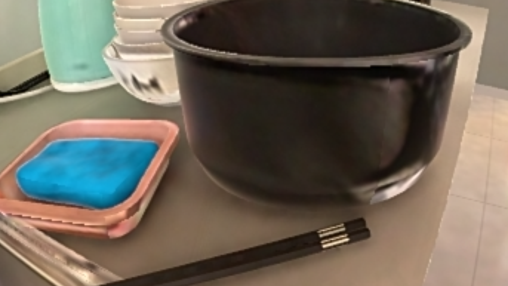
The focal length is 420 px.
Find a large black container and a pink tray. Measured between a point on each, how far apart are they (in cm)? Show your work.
Large black container: at (342, 70), depth ~ 21.9 cm
Pink tray: at (12, 197), depth ~ 27.6 cm
Difference in the image plane ~ 26.9 cm
Depth difference = 27.6 - 21.9 = 5.7 cm
Straight-line distance = sqrt(difference in the image plane**2 + depth difference**2) = sqrt(26.9**2 + 5.7**2) = 27.5 cm
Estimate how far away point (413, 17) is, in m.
0.363
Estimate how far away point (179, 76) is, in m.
0.271
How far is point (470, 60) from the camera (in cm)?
59.6
